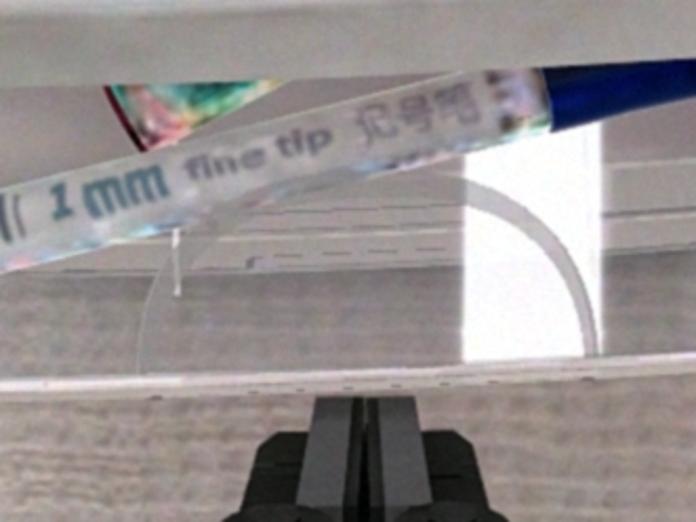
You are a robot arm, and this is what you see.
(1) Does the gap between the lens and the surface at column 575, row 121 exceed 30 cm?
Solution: no
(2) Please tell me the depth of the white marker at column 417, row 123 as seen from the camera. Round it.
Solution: 18 cm
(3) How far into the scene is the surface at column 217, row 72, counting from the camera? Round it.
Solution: 15 cm
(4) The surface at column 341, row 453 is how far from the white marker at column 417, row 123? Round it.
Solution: 7 cm
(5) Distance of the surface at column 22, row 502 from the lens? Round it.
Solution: 32 cm
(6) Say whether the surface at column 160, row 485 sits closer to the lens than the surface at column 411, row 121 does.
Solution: no
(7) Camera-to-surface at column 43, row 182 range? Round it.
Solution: 19 cm
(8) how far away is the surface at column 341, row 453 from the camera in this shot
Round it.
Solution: 13 cm
